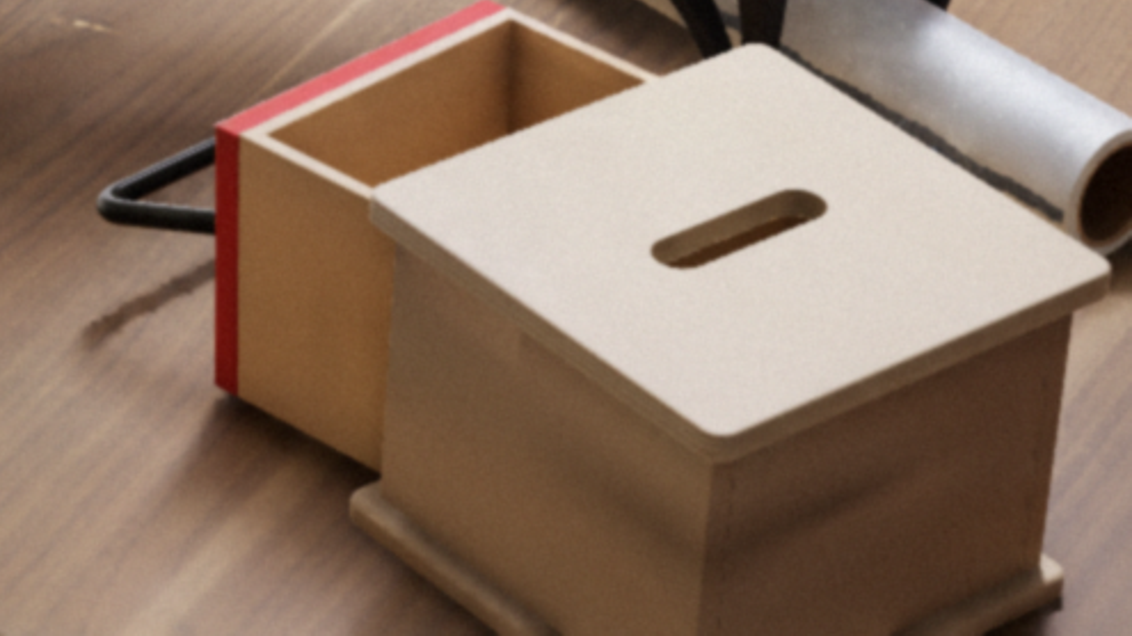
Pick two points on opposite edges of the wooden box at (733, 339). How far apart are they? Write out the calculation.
Actual span ≈ 19.0 cm
Opposite edges: (389, 339), (1070, 339)
Span in pixels = 1070 - 389 = 681 px
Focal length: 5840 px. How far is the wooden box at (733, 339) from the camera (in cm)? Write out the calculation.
Depth = focal length · actual span / span in pixels = 5840 · 19.0 / 681 = 162.9 cm
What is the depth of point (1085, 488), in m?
1.714
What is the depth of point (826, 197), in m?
1.635
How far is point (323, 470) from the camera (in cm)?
170.2
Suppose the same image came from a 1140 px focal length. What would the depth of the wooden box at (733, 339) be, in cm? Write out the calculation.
Depth = focal length · actual span / span in pixels = 1140 · 19.0 / 681 = 31.8 cm
